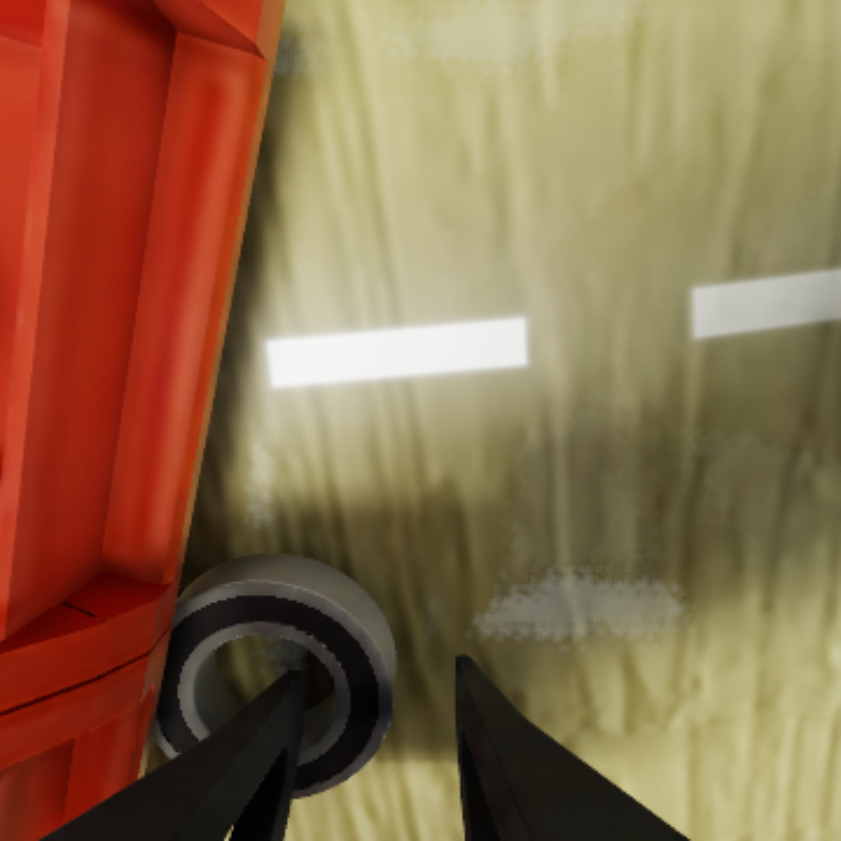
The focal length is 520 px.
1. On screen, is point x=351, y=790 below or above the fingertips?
below
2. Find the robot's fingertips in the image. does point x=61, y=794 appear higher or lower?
lower
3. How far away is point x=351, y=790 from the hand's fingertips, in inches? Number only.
1.6
